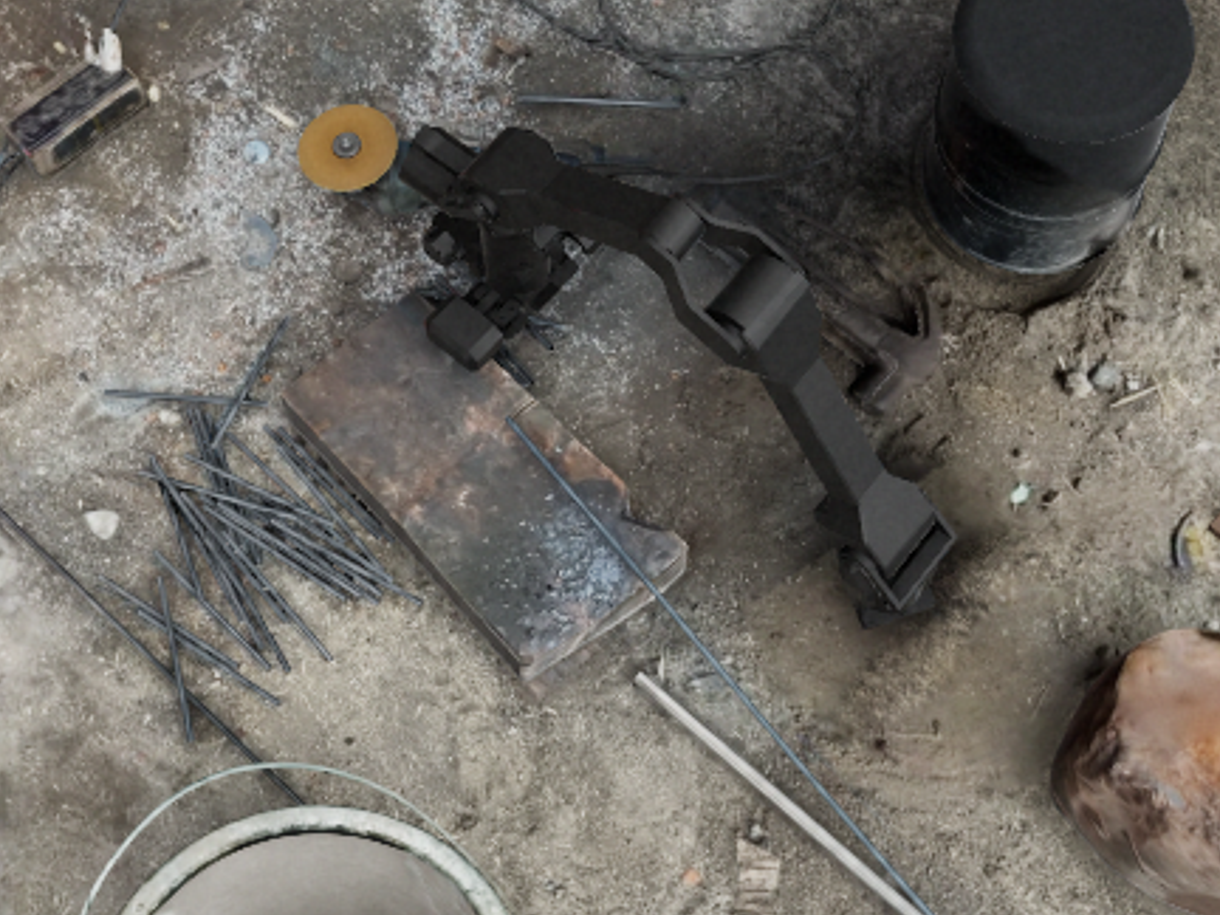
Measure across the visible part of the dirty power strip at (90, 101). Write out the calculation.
Actual size ≈ 13.2 cm
Edges: (25, 163), (126, 68)
Size in the image = sqrt((126 - 25)^2 + (163 - 68)^2) = 139 px
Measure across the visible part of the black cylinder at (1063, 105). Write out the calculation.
Actual size ≈ 18.9 cm
Edges: (943, 76), (1165, 131)
Size in the image = sqrt((1165 - 943)^2 + (131 - 76)^2) = 229 px
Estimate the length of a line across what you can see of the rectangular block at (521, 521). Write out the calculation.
Actual size ≈ 34.6 cm
Edges: (355, 336), (615, 625)
Size in the image = sqrt((615 - 355)^2 + (625 - 336)^2) = 389 px
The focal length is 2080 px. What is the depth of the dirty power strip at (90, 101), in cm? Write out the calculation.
Depth = focal length * actual size / size in the image = 2080 * 13.2 / 139 = 197.5 cm
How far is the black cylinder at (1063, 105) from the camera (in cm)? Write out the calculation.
Depth = focal length * actual size / size in the image = 2080 * 18.9 / 229 = 171.7 cm
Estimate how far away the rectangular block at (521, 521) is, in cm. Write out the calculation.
Depth = focal length * actual size / size in the image = 2080 * 34.6 / 389 = 185.0 cm
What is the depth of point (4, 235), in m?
1.96
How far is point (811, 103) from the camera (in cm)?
199.3
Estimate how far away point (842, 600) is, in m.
1.80
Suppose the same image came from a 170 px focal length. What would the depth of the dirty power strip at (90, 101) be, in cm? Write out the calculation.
Depth = focal length * actual size / size in the image = 170 * 13.2 / 139 = 16.1 cm
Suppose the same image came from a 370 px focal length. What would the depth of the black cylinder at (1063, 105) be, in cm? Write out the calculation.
Depth = focal length * actual size / size in the image = 370 * 18.9 / 229 = 30.5 cm
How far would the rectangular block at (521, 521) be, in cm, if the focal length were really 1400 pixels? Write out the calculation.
Depth = focal length * actual size / size in the image = 1400 * 34.6 / 389 = 124.5 cm
